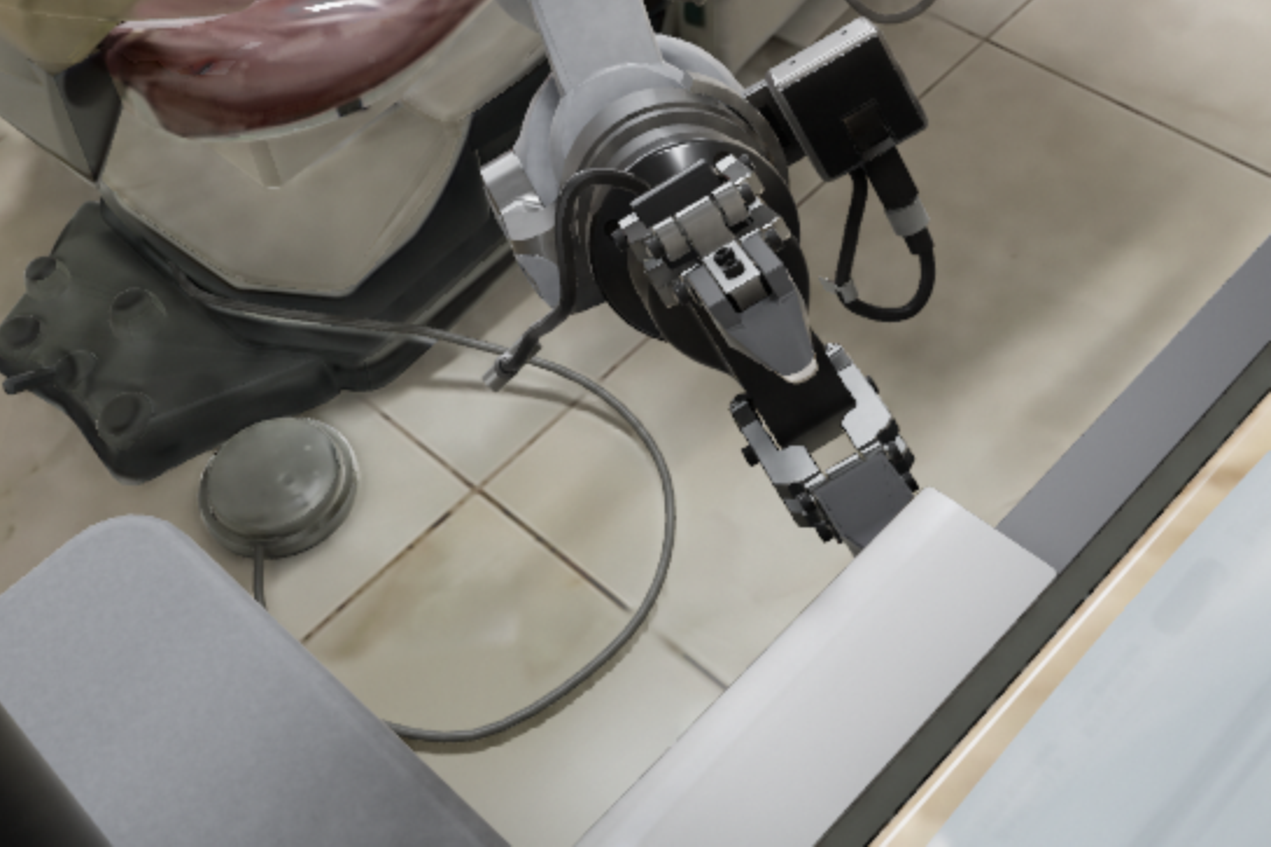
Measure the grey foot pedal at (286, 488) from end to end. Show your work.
Actual size: about 14.8 cm
Edge pixels: (198, 488), (359, 488)
Size in the image = 359 - 198 = 161 px
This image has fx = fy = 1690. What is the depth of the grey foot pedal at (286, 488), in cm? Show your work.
Depth = focal length * actual size / size in the image = 1690 * 14.8 / 161 = 155.4 cm
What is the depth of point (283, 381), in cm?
156.4
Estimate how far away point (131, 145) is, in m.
1.711
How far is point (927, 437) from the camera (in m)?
1.474
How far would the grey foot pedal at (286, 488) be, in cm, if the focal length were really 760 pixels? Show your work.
Depth = focal length * actual size / size in the image = 760 * 14.8 / 161 = 69.9 cm
